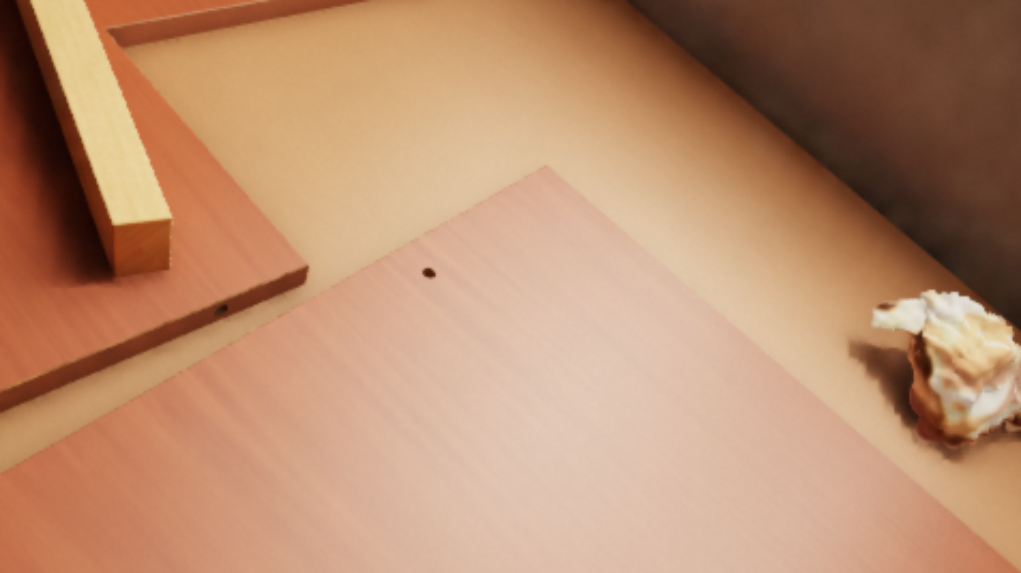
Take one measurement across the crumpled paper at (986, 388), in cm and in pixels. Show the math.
Actual size ≈ 8.5 cm
Edge pixels: (969, 443), (1007, 326)
Apparent size = √((1007 - 969)² + (443 - 326)²) = 123 px
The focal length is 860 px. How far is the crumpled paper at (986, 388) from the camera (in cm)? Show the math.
Depth = focal length × actual size / apparent size = 860 × 8.5 / 123 = 59.4 cm
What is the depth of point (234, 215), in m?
0.48
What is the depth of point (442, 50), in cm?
67.0
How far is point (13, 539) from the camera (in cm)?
34.4
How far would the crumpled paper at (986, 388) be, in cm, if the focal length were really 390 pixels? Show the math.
Depth = focal length × actual size / apparent size = 390 × 8.5 / 123 = 27.0 cm
